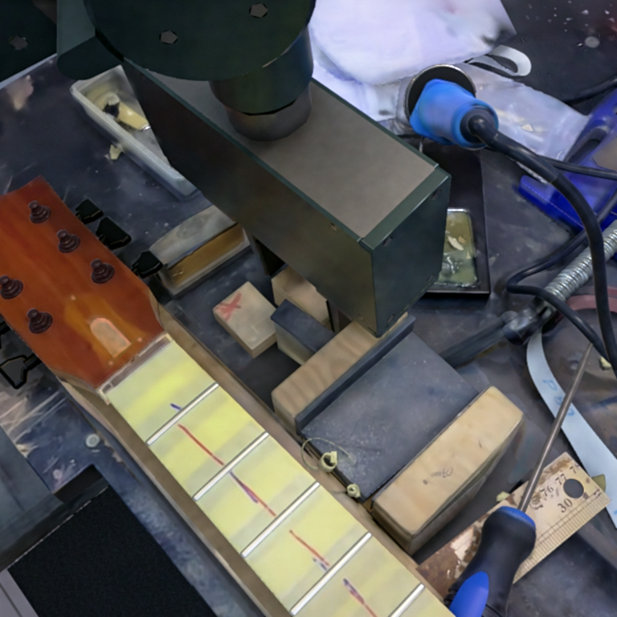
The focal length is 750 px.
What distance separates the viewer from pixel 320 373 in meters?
0.384

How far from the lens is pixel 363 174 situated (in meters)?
0.281

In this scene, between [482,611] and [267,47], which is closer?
[267,47]

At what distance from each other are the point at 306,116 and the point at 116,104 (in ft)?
1.003

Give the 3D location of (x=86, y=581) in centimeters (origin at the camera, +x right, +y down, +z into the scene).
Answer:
(-34.9, 42.8, 118.1)

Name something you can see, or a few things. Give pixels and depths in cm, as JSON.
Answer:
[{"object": "screwdriver", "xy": [505, 555], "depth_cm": 33.1}, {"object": "black power cord", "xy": [593, 230], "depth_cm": 28.6}, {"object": "blue soldering iron", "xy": [444, 104], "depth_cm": 32.0}]

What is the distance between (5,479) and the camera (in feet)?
3.741

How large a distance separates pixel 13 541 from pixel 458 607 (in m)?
1.008

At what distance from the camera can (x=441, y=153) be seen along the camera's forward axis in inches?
19.69

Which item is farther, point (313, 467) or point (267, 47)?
point (313, 467)

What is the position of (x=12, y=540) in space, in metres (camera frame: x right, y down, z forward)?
(-0.452, 0.354, 1.147)

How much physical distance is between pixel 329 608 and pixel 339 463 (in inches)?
3.52

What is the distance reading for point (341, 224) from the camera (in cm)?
27.3

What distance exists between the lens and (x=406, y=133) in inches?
20.11

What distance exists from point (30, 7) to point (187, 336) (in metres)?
0.248

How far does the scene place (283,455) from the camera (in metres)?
0.327

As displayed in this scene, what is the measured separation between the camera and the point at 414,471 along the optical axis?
358 millimetres

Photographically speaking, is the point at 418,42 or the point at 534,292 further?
the point at 418,42
